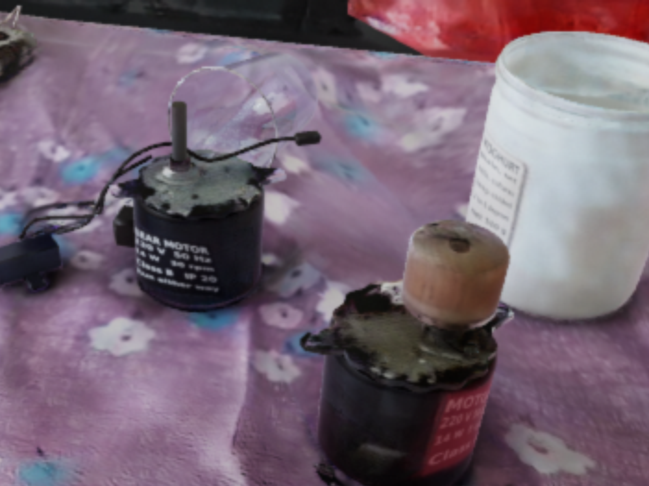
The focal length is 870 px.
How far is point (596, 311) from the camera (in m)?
0.40
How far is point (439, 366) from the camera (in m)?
0.29
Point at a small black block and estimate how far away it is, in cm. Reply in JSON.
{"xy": [24, 261], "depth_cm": 41.2}
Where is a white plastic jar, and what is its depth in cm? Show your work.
Pixel: (568, 215)
Edges: (557, 317), (612, 35)
Size in pixels = √((612 - 557)² + (317 - 35)²) = 287 px
Actual size ≈ 13.4 cm
Depth = focal length · actual size / size in pixels = 870 · 13.4 / 287 = 40.6 cm
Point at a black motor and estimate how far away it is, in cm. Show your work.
Pixel: (178, 217)
Edges: (138, 177), (260, 261)
Size in pixels = √((260 - 138)² + (261 - 177)²) = 148 px
Actual size ≈ 6.9 cm
Depth = focal length · actual size / size in pixels = 870 · 6.9 / 148 = 40.6 cm
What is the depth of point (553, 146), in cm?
35.7
